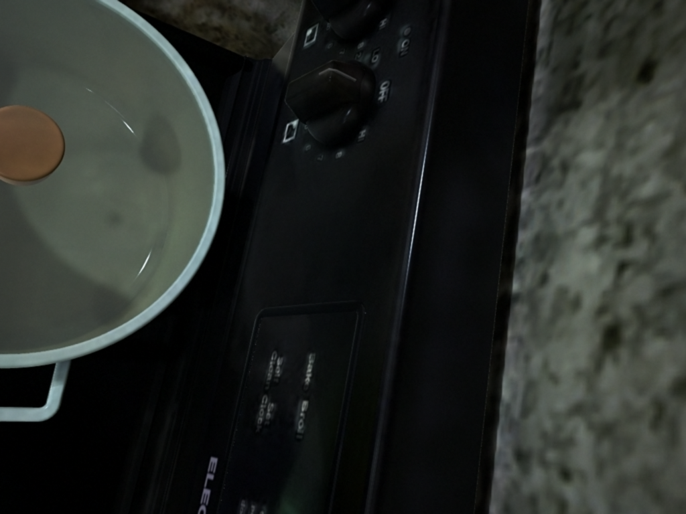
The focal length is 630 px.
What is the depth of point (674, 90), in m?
0.293
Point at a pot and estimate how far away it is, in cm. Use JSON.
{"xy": [54, 388], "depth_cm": 36.9}
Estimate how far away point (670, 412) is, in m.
0.248
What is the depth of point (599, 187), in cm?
31.8
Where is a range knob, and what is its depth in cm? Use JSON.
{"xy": [336, 94], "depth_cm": 34.2}
